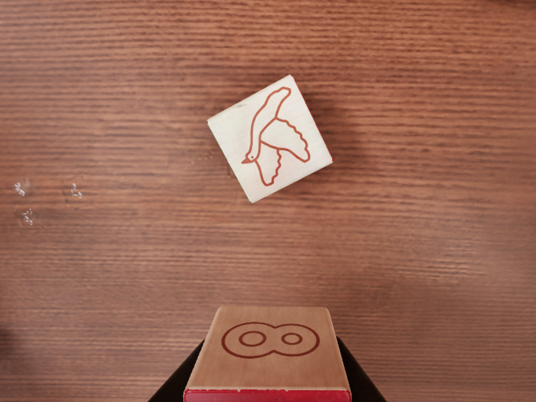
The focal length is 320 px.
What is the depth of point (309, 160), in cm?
9.9
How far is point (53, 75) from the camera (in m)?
0.124
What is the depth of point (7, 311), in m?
0.144
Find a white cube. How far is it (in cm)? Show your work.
Location: (293, 145)
Edges: (248, 96), (292, 183)
Size in the image = √((292 - 248)² + (183 - 96)²) = 97 px
Actual size ≈ 2.9 cm
Depth = focal length × actual size / size in the image = 320 × 2.9 / 97 = 9.6 cm
